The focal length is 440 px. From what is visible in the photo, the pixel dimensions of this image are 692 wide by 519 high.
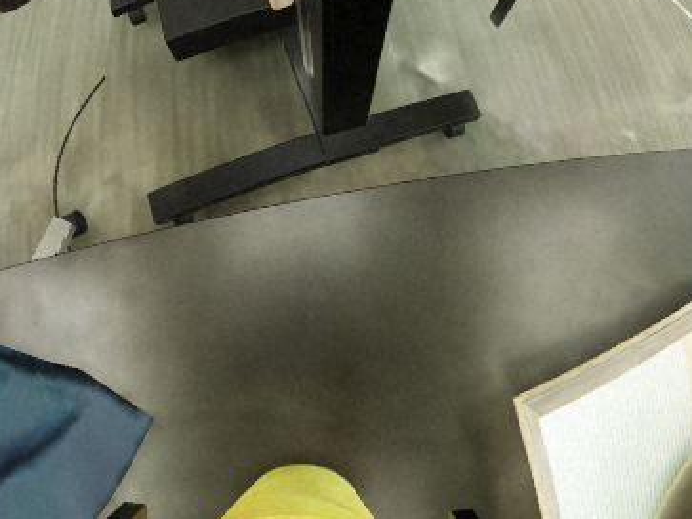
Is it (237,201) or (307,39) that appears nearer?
(307,39)

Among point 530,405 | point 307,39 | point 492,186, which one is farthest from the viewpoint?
point 307,39

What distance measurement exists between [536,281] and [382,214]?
83mm

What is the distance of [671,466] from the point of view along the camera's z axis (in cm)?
15.9

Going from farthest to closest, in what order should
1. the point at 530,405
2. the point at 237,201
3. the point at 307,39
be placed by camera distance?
the point at 237,201
the point at 307,39
the point at 530,405

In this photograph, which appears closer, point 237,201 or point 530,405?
point 530,405

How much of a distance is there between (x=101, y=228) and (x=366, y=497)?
3.096 feet

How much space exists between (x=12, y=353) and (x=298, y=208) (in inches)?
6.68

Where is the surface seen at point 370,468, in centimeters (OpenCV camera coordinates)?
(1.2, 9.6, 19.0)

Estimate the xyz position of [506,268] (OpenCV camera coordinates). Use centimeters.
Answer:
(7.7, 0.4, 20.6)

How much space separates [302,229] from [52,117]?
1109 millimetres

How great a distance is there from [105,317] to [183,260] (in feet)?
0.161

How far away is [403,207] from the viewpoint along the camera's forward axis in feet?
0.677

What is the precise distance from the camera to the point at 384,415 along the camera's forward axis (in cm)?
19.3

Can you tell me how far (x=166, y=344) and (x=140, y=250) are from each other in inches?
1.83

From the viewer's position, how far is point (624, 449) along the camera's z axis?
0.159 m

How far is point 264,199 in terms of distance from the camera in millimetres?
946

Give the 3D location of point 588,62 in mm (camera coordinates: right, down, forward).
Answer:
(693, -563, 1056)

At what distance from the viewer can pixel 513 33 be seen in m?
1.049

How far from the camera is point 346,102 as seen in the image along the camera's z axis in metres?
0.747

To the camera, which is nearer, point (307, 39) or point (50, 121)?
point (307, 39)

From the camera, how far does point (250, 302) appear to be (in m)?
0.196

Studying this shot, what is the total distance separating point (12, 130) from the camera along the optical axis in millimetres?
933
